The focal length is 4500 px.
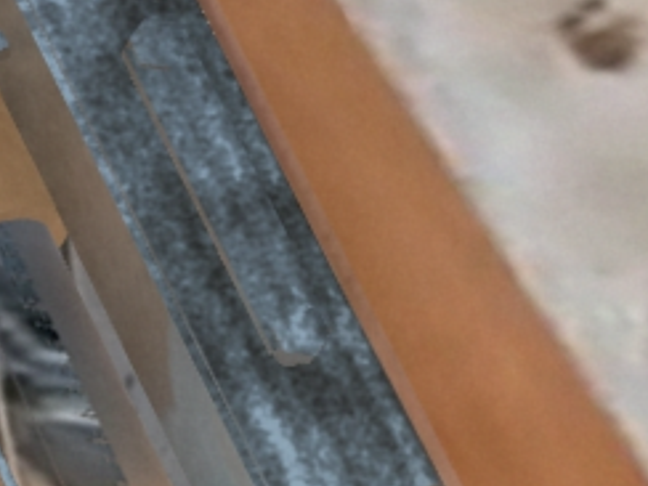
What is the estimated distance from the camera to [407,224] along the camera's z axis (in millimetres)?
1112

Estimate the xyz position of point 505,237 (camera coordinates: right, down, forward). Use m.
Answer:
(0.044, -0.001, 1.097)

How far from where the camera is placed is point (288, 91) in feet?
3.706

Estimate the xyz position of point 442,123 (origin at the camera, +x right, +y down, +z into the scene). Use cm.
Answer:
(2.9, -2.9, 110.7)

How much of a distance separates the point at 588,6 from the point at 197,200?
0.358ft

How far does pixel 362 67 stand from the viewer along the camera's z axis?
3.660 feet

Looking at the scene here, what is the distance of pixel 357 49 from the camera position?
3.662ft

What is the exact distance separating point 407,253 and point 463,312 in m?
0.021

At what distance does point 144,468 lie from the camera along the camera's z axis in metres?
1.156

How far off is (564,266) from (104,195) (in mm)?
126

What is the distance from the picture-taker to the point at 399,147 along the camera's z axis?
1.111m

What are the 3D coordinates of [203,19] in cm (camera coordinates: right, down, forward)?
(-3.1, -5.8, 116.5)

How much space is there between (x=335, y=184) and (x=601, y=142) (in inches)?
2.70

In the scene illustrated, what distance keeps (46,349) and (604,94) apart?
0.533ft

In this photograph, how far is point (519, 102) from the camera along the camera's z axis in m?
1.109

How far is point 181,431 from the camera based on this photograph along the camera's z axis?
115.4 centimetres

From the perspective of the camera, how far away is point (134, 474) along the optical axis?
115.2 centimetres
